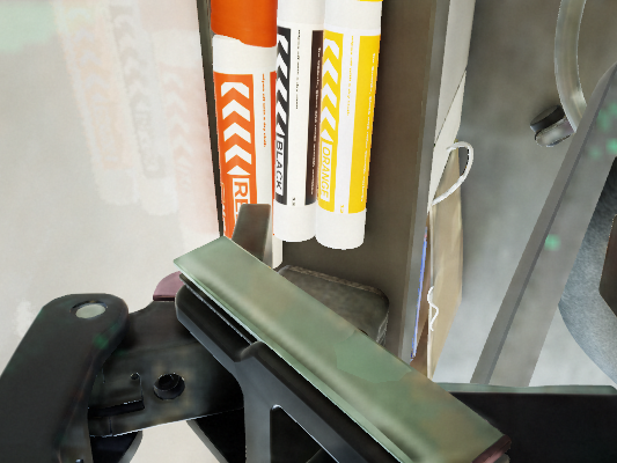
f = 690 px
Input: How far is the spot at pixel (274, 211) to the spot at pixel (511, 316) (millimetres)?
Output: 106
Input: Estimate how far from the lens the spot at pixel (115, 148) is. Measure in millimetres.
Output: 196
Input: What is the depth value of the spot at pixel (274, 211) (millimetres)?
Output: 263
